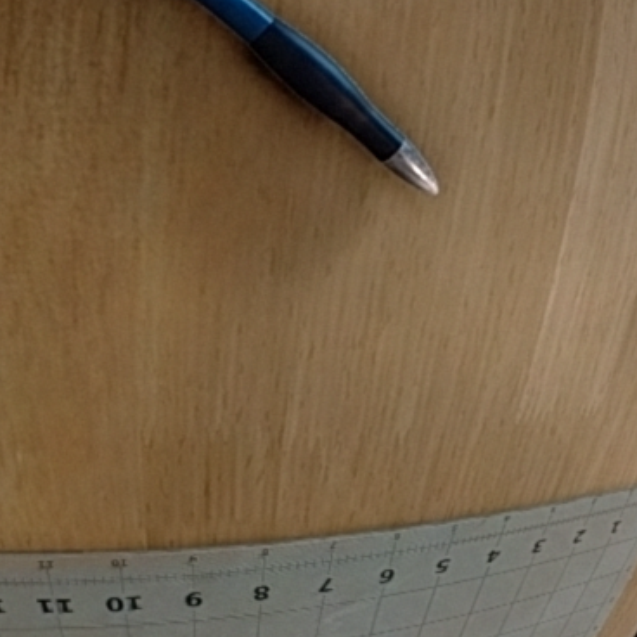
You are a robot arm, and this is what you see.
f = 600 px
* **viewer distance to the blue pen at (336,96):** 5.5 in
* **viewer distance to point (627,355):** 8.7 in
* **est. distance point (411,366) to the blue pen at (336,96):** 3.5 in
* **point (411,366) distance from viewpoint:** 7.5 in
